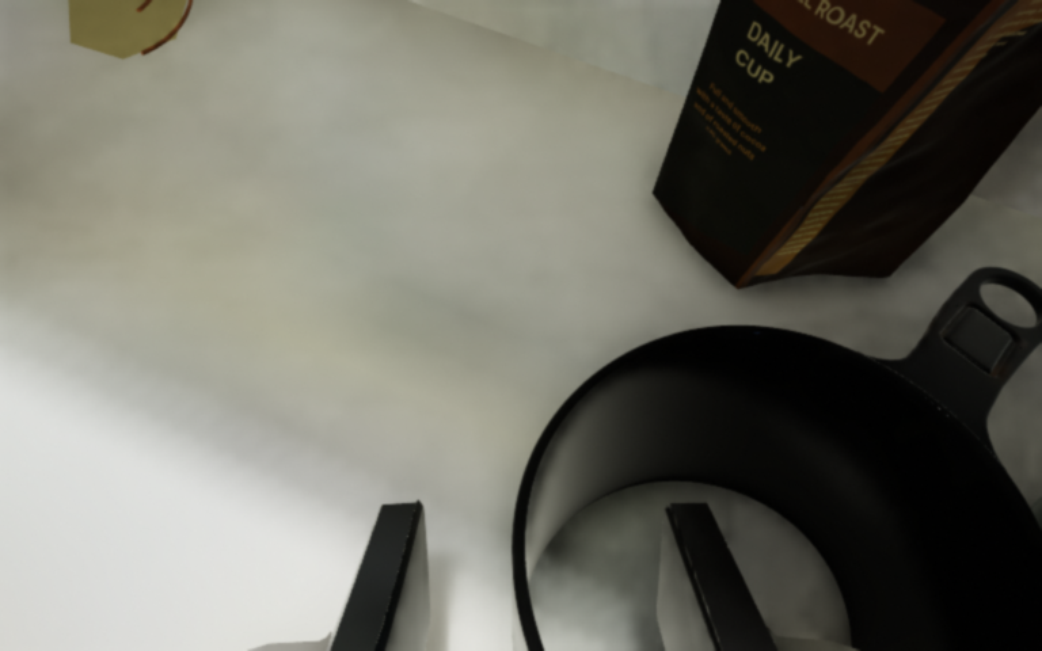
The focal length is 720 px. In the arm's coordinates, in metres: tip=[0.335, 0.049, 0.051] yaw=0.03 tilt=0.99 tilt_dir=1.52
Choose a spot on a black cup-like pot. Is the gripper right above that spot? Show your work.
Black cup-like pot: at (909, 528)
Going straight down, the gripper lands at: (523, 608)
Error right in the image ≈ 0.081 m
Error up in the image ≈ 0.019 m
Image right, in the arm's axes = (cos(yaw), sin(yaw)) = (cos(0.03), sin(0.03)) = (1.000, 0.030)
Image up, in the arm's axes = (-sin(yaw), cos(yaw)) = (-0.030, 1.000)
Move = error right × image right + error up × image up = 0.081 × (1.000, 0.030) + 0.019 × (-0.030, 1.000) = (0.080, 0.021) m
Goal = tip + move = (0.335, 0.049) + (0.080, 0.021) = (0.415, 0.070) m
Length of the move = √(0.080² + 0.021²) = 0.083 m
Lined up (within 0.02 m)? 0.083 ≥ 0.02, so no
